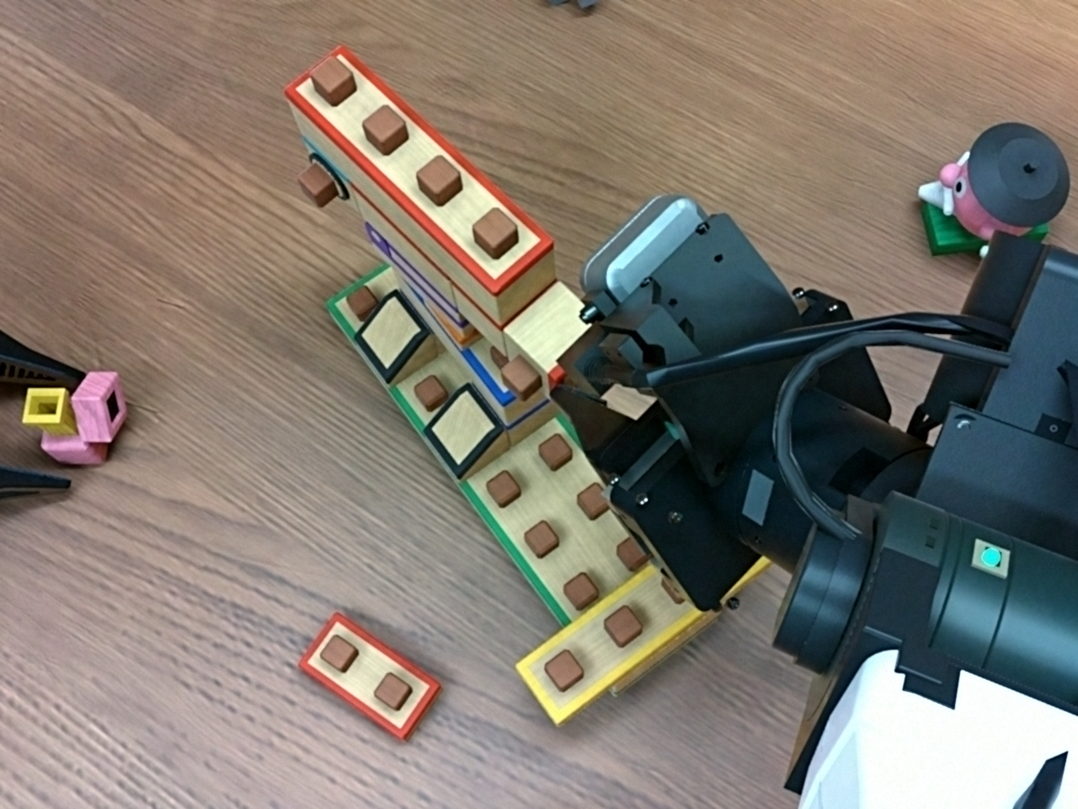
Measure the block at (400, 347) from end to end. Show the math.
Actual span ≈ 3.9 cm
Edges: (373, 310), (417, 370)
Span in pixels = sqrt((417 - 373)^2 + (370 - 310)^2) = 74 px
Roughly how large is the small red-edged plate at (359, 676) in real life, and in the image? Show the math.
Actual span ≈ 6.5 cm
Edges: (316, 637), (426, 715)
Span in pixels = sqrt((426 - 316)^2 + (715 - 637)^2) = 135 px
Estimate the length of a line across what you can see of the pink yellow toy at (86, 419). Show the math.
Actual span ≈ 4.2 cm
Edges: (43, 430), (127, 410)
Span in pixels = sqrt((127 - 43)^2 + (430 - 410)^2) = 86 px
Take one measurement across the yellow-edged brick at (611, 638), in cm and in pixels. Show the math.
Actual span ≈ 3.3 cm
Edges: (590, 609), (635, 669)
Span in pixels = sqrt((635 - 590)^2 + (669 - 609)^2) = 75 px
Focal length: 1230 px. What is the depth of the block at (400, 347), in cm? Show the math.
Depth = focal length * actual span / span in pixels = 1230 * 3.9 / 74 = 64.8 cm
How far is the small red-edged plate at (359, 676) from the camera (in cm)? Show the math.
Depth = focal length * actual span / span in pixels = 1230 * 6.5 / 135 = 59.2 cm
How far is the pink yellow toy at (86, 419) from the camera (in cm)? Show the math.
Depth = focal length * actual span / span in pixels = 1230 * 4.2 / 86 = 60.1 cm
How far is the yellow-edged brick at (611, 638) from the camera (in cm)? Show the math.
Depth = focal length * actual span / span in pixels = 1230 * 3.3 / 75 = 54.1 cm
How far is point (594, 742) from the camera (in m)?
0.589
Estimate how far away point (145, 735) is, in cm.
60.1
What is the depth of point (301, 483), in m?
0.642
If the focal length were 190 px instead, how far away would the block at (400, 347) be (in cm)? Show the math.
Depth = focal length * actual span / span in pixels = 190 * 3.9 / 74 = 10.0 cm
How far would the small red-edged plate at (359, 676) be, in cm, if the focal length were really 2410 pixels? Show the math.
Depth = focal length * actual span / span in pixels = 2410 * 6.5 / 135 = 116.0 cm
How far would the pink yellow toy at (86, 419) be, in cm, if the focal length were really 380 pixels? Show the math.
Depth = focal length * actual span / span in pixels = 380 * 4.2 / 86 = 18.6 cm
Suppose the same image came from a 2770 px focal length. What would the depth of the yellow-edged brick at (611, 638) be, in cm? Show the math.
Depth = focal length * actual span / span in pixels = 2770 * 3.3 / 75 = 121.9 cm
